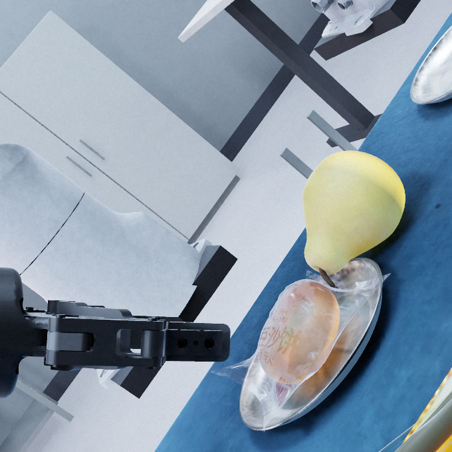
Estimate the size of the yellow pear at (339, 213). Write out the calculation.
Physical span ~ 8.2 cm
Opposite edges: (304, 249), (388, 165)
Span in the image = sqrt((388 - 304)**2 + (249 - 165)**2) = 119 px
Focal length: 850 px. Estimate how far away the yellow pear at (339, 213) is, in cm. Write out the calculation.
Distance from the camera = focal length * physical span / span in the image = 850 * 8.2 / 119 = 58.6 cm
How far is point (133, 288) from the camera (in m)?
0.826
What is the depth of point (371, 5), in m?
0.982
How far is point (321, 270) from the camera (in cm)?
59.3
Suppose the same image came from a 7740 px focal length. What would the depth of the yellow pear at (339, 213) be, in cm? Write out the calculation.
Distance from the camera = focal length * physical span / span in the image = 7740 * 8.2 / 119 = 533.3 cm
